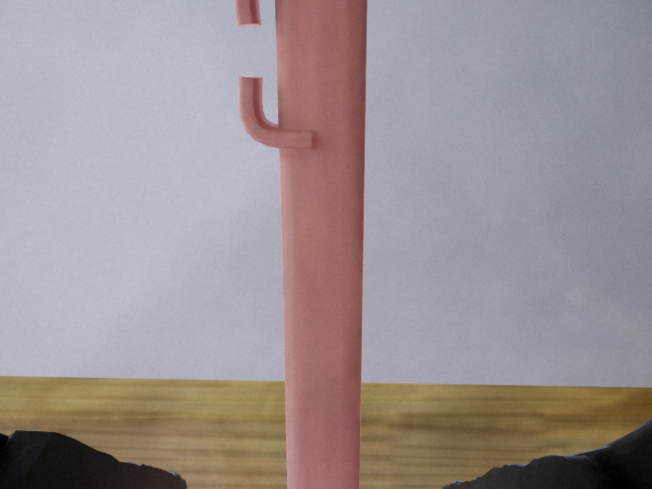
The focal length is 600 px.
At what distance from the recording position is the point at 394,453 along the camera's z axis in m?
0.191

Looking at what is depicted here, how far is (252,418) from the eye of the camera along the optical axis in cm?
18.3

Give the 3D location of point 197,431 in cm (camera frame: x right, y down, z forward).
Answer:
(-4.0, 5.8, 18.5)

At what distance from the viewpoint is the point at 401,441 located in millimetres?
188

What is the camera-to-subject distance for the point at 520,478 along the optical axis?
0.227 feet

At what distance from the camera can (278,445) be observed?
189 millimetres

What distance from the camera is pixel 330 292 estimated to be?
0.122 m

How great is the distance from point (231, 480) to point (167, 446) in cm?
2.6

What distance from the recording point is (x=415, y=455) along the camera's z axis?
0.192 meters

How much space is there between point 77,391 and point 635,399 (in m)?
0.179

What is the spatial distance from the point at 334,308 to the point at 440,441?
0.088m

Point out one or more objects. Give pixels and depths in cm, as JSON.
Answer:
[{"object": "thick pink hanger", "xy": [326, 41], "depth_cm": 10.8}]

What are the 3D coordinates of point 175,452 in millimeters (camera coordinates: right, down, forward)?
(-48, 66, 190)

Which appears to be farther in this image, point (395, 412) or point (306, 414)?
point (395, 412)

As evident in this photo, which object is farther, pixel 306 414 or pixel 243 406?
pixel 243 406

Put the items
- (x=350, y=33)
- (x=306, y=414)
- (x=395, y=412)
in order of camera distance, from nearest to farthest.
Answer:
(x=350, y=33) < (x=306, y=414) < (x=395, y=412)

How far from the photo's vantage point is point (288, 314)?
0.124m

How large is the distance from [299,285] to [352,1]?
55mm
